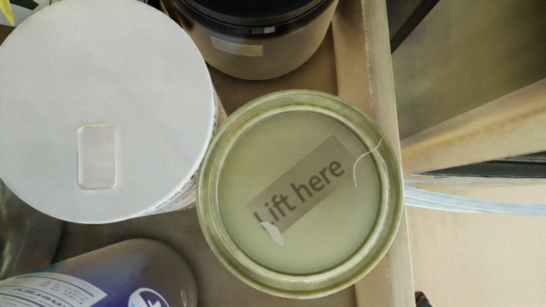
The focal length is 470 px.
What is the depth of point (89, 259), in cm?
19.9
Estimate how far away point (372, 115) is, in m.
0.221
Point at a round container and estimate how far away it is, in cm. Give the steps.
Pixel: (281, 160)
Endpoints: (258, 289), (341, 98)
Size in the image = sqrt((341 - 258)**2 + (289 - 98)**2) = 208 px
Real size ~ 7.8 cm
Depth = focal length * real size / size in the image = 470 * 7.8 / 208 = 17.6 cm
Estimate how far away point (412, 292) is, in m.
0.213
